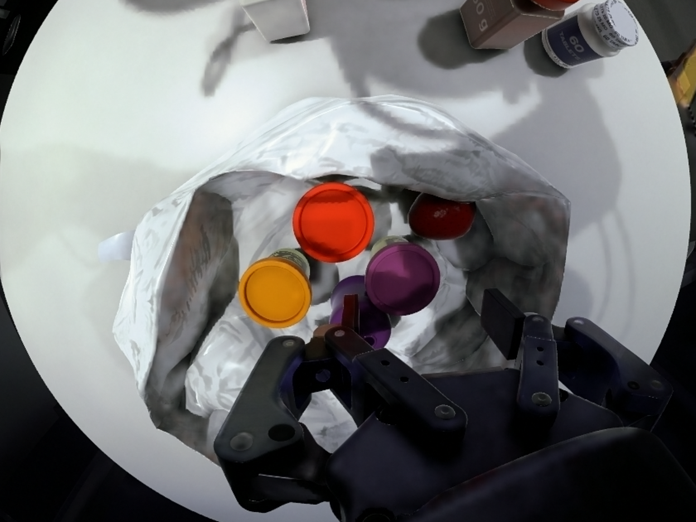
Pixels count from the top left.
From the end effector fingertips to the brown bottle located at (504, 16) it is 19.2 cm.
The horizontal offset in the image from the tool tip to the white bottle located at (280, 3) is 8.1 cm to the left.
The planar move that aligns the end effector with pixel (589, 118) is 18.8 cm to the right and 13.9 cm up.
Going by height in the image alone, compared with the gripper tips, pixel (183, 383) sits lower.
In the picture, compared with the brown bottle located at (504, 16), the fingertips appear lower.
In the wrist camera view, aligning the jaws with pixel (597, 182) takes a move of 20.4 cm to the right and 7.8 cm up.
